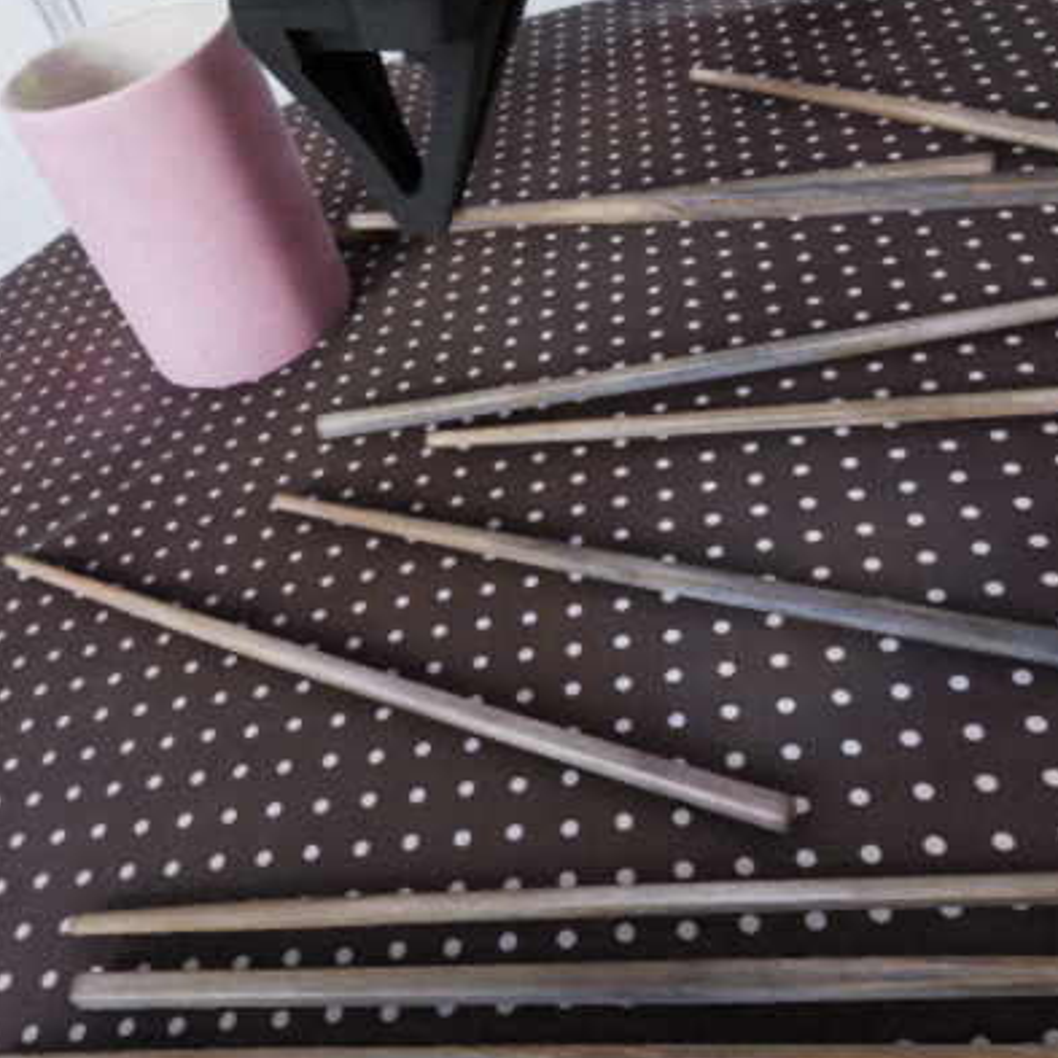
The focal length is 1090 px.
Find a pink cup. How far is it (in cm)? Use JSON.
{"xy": [184, 162], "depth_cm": 34.0}
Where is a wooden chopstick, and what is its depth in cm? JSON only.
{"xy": [895, 189], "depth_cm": 26.4}
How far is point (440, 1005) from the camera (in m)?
0.22
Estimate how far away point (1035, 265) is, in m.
0.32
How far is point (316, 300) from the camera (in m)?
0.39
